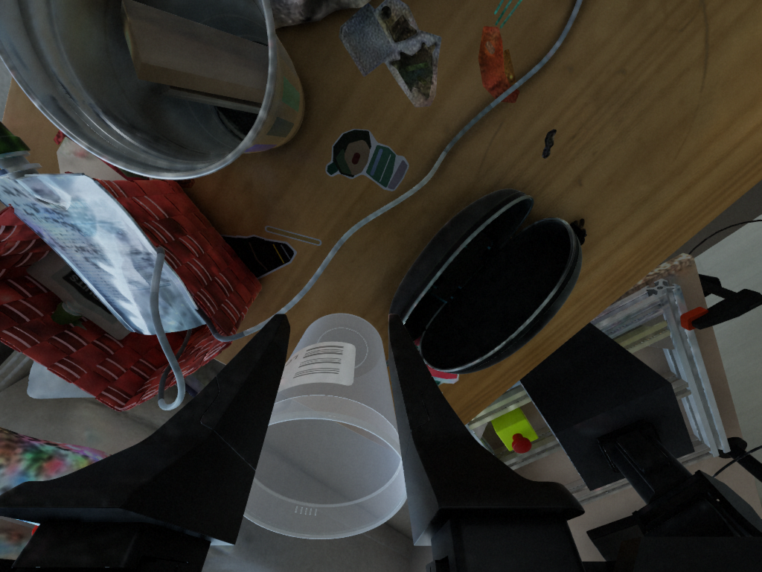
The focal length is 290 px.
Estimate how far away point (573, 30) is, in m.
0.197
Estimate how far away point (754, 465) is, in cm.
64.5
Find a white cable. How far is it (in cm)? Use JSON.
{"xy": [495, 102], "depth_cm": 20.7}
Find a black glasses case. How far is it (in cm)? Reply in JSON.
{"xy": [515, 289], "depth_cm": 24.9}
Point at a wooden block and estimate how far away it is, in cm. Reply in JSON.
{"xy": [203, 62], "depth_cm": 13.9}
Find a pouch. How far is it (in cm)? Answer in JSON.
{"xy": [98, 257], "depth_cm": 16.3}
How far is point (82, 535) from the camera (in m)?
0.060
